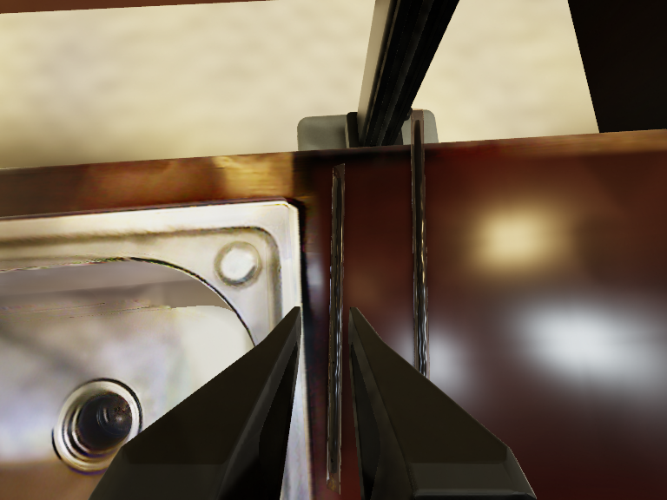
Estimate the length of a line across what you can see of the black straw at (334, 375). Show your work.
Actual span: about 21.9 cm
Opposite edges: (333, 491), (338, 165)
Span in pixels = sqrt((338 - 333)^2 + (491 - 165)^2) = 326 px
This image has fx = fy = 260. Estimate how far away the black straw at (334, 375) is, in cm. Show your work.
Depth = focal length * actual span / span in pixels = 260 * 21.9 / 326 = 17.5 cm
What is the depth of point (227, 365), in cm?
34.7
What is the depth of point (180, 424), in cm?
4.7
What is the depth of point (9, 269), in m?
0.194
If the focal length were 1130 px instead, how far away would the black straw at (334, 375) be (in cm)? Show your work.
Depth = focal length * actual span / span in pixels = 1130 * 21.9 / 326 = 75.9 cm
